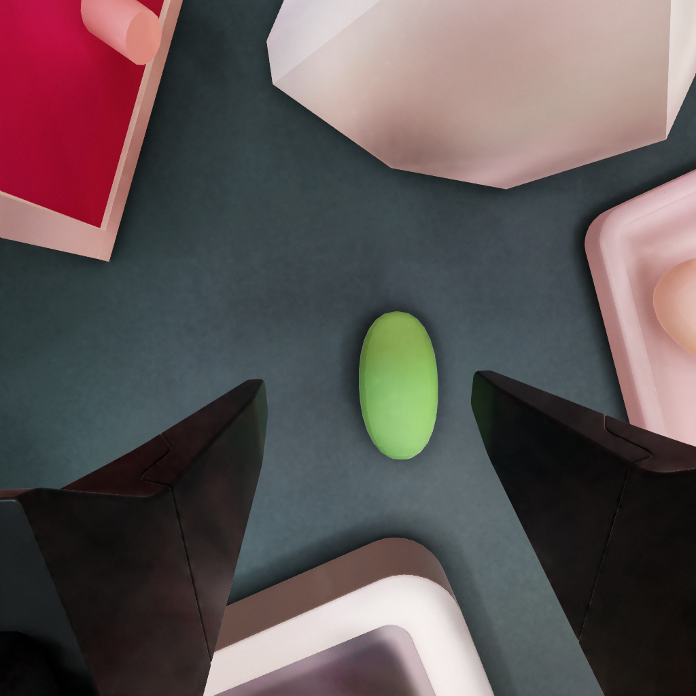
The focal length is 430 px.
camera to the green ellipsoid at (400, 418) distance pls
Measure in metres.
0.169 m
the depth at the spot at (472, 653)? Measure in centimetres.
17.1 cm
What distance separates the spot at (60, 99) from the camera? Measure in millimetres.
135 mm
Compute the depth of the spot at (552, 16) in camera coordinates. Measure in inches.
3.8 in
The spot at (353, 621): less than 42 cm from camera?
yes
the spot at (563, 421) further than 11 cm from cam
no
